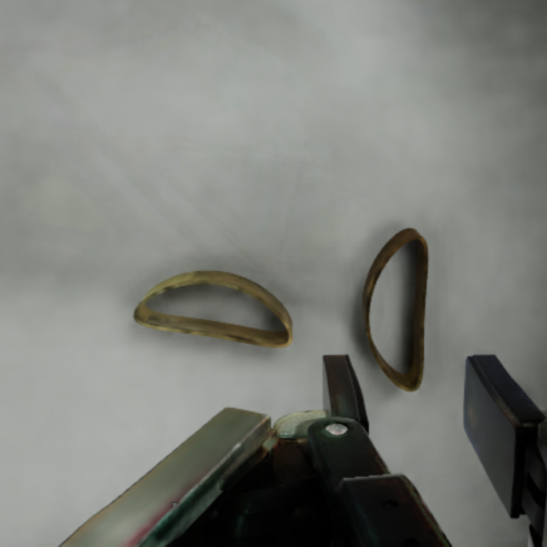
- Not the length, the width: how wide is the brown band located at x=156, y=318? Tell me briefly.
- I'd put it at 2.2 centimetres.
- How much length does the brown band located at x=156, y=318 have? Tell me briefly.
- It's about 4.8 centimetres long.
